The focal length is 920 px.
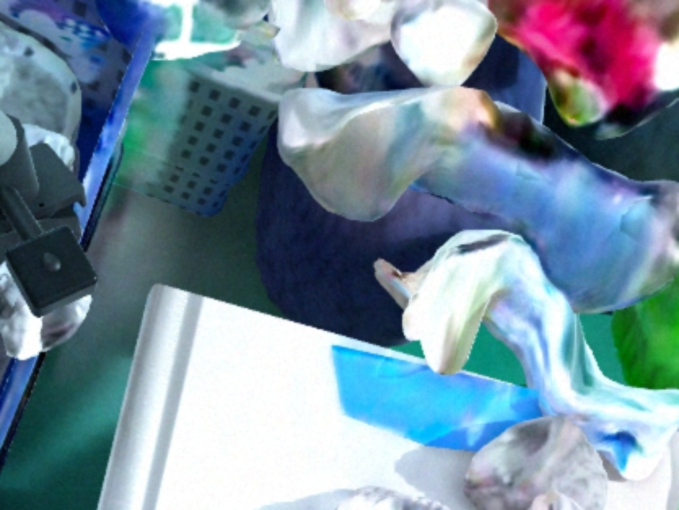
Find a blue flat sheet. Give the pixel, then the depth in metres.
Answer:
(388, 390), 0.761 metres

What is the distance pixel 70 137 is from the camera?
1020 millimetres

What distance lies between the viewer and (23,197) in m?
0.574

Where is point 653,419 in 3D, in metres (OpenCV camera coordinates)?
(0.271, 0.142, 0.803)

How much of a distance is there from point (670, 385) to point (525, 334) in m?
0.165

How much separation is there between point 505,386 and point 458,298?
0.290 ft

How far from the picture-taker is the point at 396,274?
85.5cm

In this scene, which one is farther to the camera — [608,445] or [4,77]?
[4,77]

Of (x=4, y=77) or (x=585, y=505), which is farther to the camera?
(x=4, y=77)

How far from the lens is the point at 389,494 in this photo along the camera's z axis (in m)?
0.693

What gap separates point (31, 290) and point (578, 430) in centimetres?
48.2

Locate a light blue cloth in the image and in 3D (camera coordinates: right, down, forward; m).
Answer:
(495, 281), at (0.146, 0.025, 0.869)

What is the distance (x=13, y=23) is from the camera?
3.377 ft

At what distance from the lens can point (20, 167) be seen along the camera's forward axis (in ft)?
1.843

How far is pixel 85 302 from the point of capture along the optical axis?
67.0 cm

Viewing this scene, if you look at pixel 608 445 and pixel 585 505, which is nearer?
pixel 585 505

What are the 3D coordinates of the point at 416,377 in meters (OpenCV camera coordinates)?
(0.064, 0.103, 0.773)

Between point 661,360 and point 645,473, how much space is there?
145mm

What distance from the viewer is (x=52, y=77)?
0.990 m
